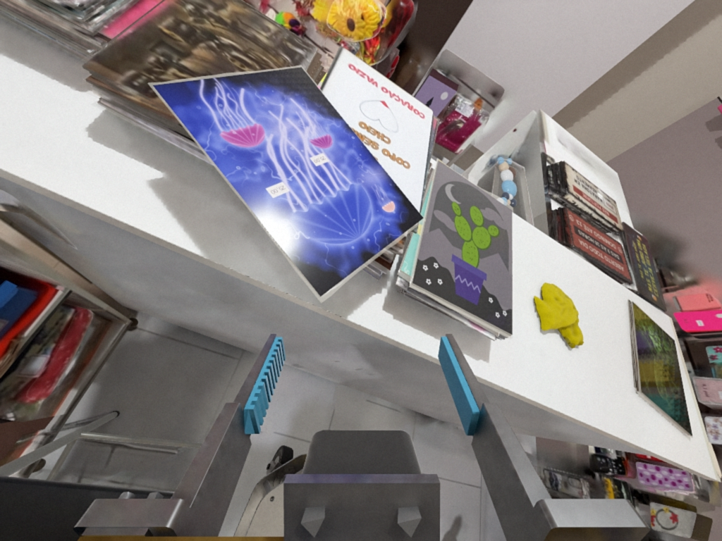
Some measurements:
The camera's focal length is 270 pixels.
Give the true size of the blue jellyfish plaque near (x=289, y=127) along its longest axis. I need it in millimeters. 297 mm.
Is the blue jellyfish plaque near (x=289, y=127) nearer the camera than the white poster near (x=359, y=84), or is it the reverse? Going with the blue jellyfish plaque.
